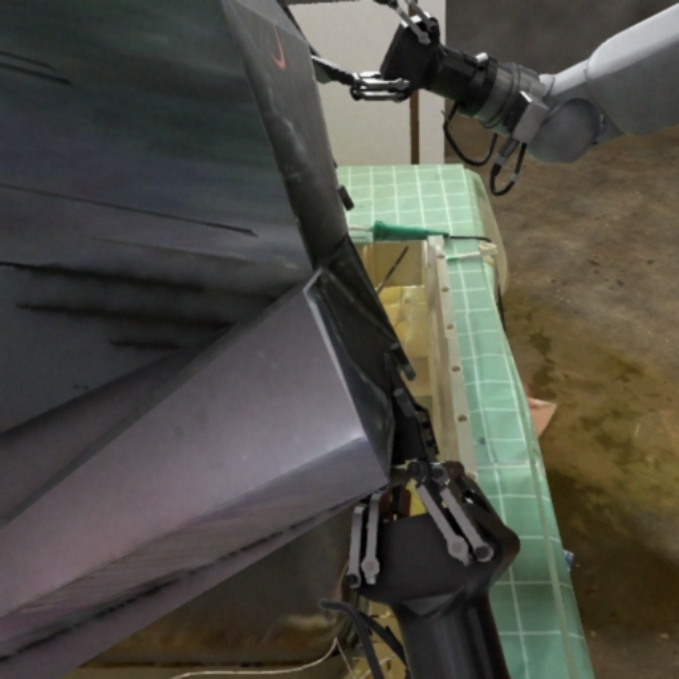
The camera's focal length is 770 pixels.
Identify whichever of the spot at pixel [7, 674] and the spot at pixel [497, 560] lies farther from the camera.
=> spot at pixel [7, 674]
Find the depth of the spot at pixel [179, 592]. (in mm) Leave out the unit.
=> 426
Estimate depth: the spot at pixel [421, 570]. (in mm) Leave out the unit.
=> 395
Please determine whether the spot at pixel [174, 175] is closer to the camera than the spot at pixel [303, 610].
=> Yes
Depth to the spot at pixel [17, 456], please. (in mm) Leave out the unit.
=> 476
